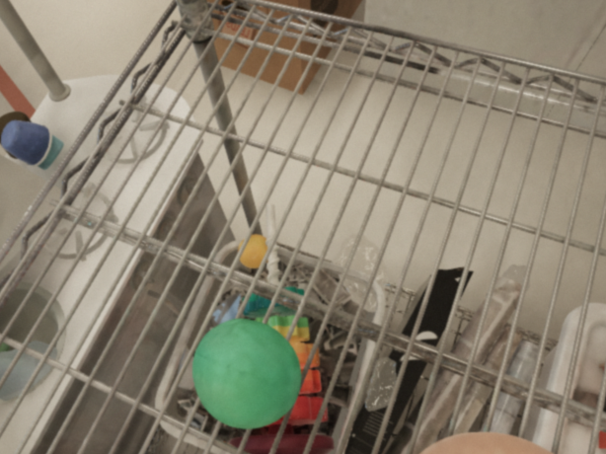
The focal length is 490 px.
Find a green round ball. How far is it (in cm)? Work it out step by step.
Position in the image: (252, 376)
Opposite edges: (246, 318), (246, 429)
Size in pixels = 429 − 318 = 111 px
Physical size ≈ 6.5 cm
Depth = focal length × physical size ÷ size in pixels = 490 × 6.5 ÷ 111 = 28.7 cm
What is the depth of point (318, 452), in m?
0.67
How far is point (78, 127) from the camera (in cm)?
79.0
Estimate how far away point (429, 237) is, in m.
1.15
